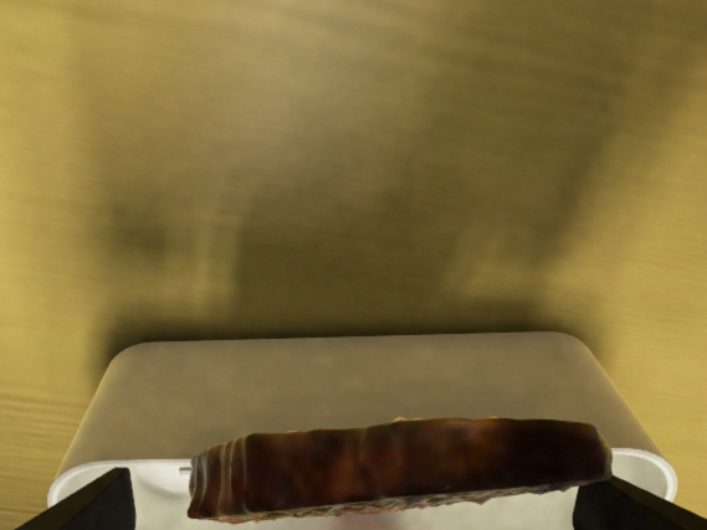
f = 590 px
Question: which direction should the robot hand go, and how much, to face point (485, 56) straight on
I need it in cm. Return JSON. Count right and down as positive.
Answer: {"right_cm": 3.1, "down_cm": -8.2}

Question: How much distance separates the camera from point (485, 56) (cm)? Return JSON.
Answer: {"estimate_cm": 13.7}

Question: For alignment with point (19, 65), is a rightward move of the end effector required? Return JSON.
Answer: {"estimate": false}

